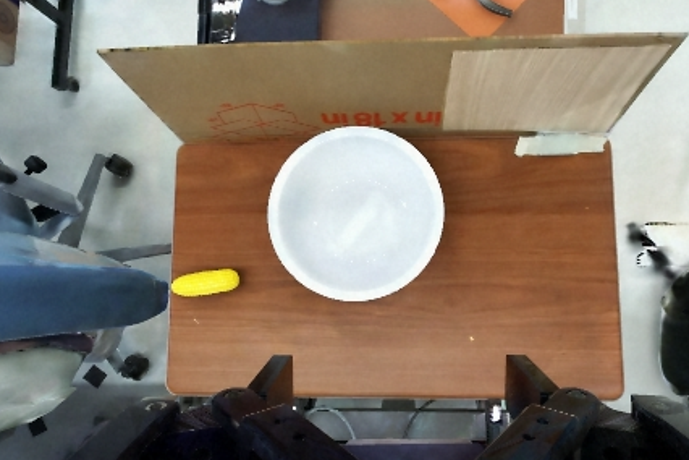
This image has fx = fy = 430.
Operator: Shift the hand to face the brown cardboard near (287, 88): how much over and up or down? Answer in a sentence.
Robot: In the plane perpendicular to the gripper's axis, the tool must move to align with the brown cardboard near (287, 88) by 11.9cm to the left and 21.5cm up.
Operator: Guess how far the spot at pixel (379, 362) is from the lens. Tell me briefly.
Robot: The spot at pixel (379, 362) is at a depth of 55.8cm.
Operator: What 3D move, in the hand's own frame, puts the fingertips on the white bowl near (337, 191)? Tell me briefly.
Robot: Go 6.7cm to the left, 9.7cm up and 40.7cm forward.
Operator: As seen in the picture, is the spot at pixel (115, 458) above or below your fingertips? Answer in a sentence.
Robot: In the picture, the spot at pixel (115, 458) is below the fingertips.
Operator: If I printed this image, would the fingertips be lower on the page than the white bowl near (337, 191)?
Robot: Yes.
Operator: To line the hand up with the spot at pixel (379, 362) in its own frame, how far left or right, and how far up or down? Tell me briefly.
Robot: Move the gripper 1.0cm to the left and 12.5cm down.
